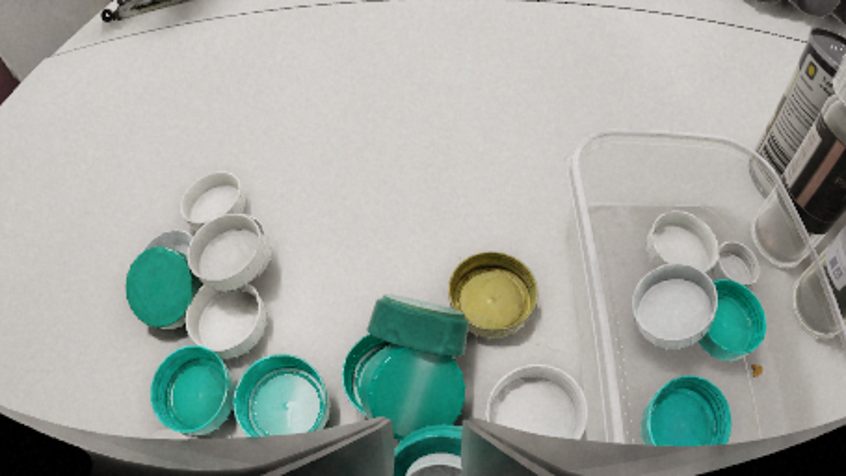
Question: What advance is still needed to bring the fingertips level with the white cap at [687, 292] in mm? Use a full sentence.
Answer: The white cap at [687, 292] lies ahead of the gripper tips, along the gripper axis, by 97 mm.

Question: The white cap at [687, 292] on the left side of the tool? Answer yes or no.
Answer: No

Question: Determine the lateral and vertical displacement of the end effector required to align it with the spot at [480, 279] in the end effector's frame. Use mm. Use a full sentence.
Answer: To center the spot at [480, 279] on the tool axis, the gripper moves 23 mm right and 29 mm down.

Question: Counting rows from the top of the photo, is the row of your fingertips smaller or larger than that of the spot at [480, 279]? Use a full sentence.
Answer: The row number is larger for the fingertips.

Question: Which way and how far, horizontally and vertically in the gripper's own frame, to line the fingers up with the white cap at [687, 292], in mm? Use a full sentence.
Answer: In the gripper's own frame, pointing the fingers straight at the white cap at [687, 292] calls for a shift of 121 mm right and 27 mm down.

